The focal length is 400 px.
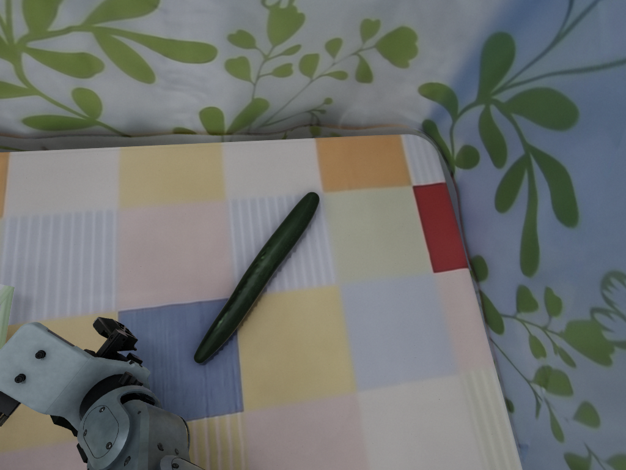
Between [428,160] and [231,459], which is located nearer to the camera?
[231,459]

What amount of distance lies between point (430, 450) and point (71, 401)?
0.41m

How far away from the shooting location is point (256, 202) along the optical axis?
0.58m

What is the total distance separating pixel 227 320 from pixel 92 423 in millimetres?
219

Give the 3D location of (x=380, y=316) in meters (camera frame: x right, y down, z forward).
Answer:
(0.093, 0.112, 0.547)

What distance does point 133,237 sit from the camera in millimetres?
540

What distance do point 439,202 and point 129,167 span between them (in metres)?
0.47

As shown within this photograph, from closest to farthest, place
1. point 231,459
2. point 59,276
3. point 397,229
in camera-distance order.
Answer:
point 231,459, point 59,276, point 397,229

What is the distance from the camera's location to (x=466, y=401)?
0.52 metres

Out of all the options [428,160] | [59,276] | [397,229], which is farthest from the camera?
[428,160]

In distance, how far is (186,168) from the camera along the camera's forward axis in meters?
0.58

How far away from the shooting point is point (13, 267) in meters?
0.51

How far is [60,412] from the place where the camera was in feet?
1.00

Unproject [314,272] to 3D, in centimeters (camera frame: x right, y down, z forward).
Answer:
(0.2, 5.2, 55.7)

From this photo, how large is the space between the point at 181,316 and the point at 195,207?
0.504 feet

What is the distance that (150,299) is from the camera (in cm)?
51.6

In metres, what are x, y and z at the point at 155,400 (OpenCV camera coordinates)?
(-0.126, 0.132, 0.318)

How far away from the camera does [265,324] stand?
0.52 metres

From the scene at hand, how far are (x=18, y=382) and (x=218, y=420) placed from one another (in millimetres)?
244

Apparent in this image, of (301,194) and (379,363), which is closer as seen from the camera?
(379,363)

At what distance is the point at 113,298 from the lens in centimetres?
51.0

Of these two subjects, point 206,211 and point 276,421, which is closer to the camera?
point 276,421

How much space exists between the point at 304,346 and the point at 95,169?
1.266 feet
